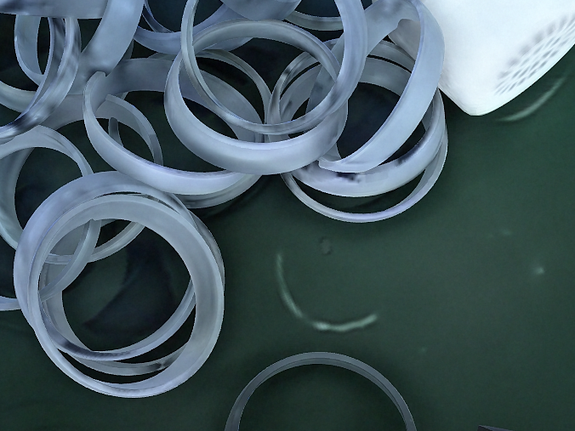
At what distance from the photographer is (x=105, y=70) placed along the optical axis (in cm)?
28.3

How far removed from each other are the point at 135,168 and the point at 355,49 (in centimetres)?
7.7

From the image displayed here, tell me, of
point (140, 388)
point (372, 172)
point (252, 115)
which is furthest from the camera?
point (252, 115)

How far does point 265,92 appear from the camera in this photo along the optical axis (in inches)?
11.80

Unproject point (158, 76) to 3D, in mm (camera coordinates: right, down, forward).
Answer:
(-47, -50, 302)

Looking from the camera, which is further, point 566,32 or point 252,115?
point 252,115

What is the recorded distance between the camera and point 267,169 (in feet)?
0.873

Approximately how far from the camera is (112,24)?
275 mm

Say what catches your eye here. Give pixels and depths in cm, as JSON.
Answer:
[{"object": "grey ring", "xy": [234, 421], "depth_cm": 25.8}]

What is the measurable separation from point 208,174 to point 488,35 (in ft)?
0.326

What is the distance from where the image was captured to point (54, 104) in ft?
0.883

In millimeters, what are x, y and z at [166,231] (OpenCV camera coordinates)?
(-40, 5, 272)

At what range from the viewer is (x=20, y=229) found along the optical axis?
28.8 cm

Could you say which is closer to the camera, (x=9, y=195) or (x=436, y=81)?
(x=436, y=81)

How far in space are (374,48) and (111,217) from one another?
114 millimetres

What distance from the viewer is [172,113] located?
0.271 metres

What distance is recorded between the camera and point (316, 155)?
0.271 metres

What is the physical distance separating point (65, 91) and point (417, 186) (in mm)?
127
